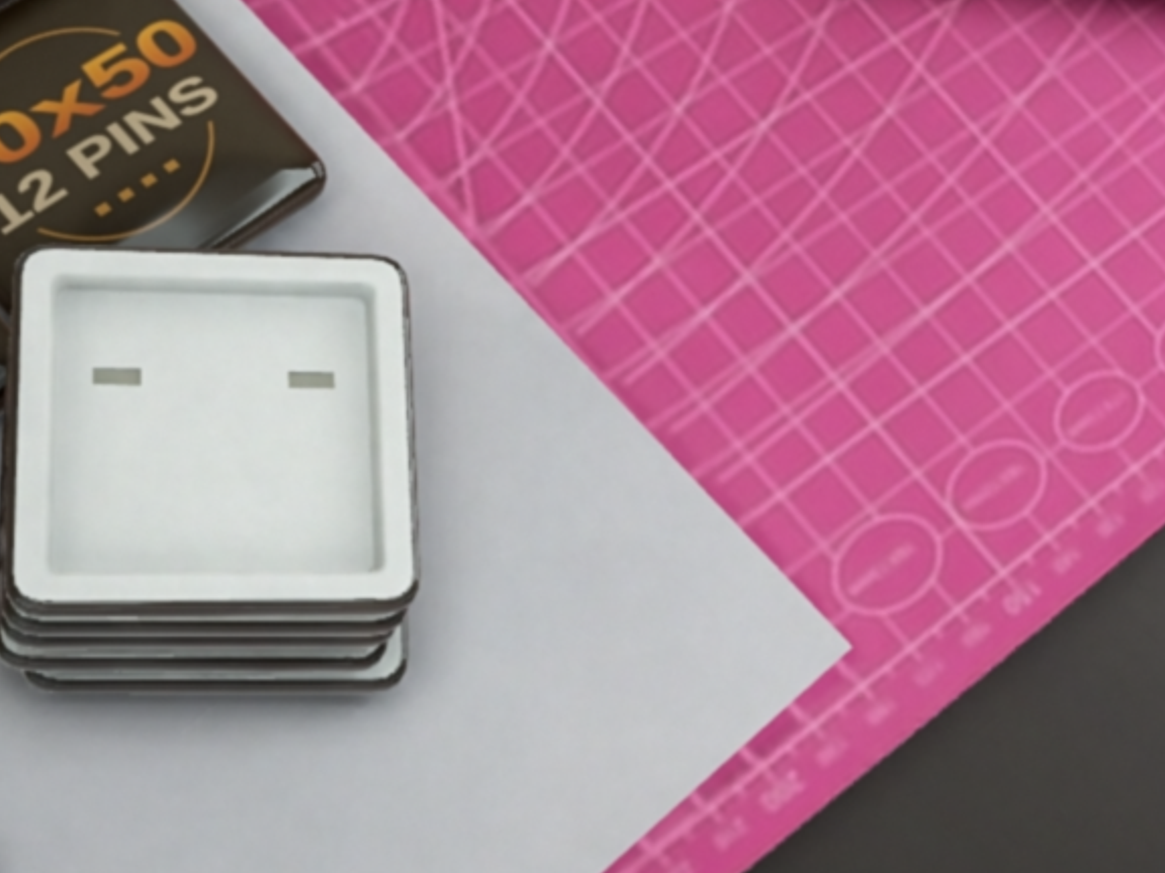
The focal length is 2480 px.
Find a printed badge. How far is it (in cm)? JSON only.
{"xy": [85, 156], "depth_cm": 35.5}
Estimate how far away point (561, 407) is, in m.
0.37
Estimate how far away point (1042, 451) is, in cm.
38.6
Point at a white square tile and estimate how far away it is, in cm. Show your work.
Position in the image: (261, 382)
Edge pixels: (8, 431), (414, 431)
Apparent size = 414 - 8 = 406 px
Actual size ≈ 5.0 cm
Depth = focal length * actual size / apparent size = 2480 * 5.0 / 406 = 30.5 cm
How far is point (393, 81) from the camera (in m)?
0.38
